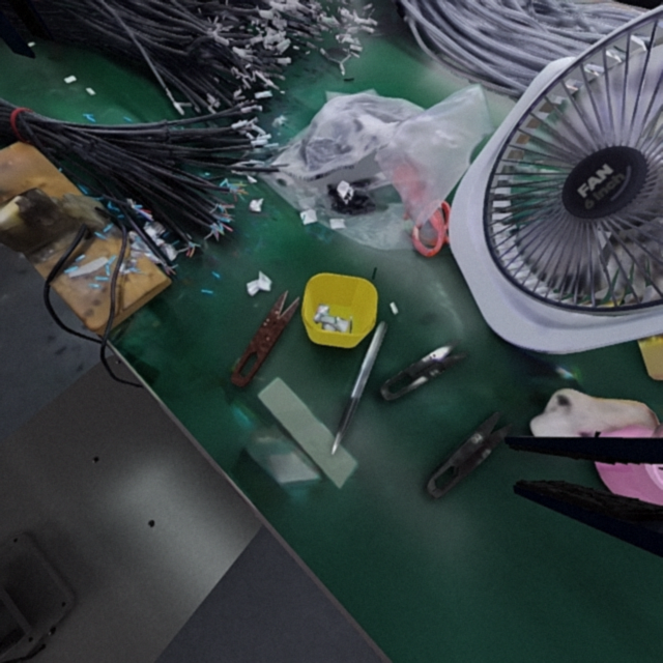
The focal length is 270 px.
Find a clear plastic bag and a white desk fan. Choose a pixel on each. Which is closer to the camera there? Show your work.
Clear plastic bag: at (356, 136), depth ≈ 30.1 cm
White desk fan: at (614, 173), depth ≈ 16.6 cm
Compare the depths: 16.6 < 30.1
Answer: white desk fan
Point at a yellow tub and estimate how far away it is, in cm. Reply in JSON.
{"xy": [356, 293], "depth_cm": 24.9}
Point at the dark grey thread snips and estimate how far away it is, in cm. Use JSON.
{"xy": [460, 461], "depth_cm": 23.2}
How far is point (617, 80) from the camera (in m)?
0.17
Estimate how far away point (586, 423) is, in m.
0.25
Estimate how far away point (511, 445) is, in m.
0.14
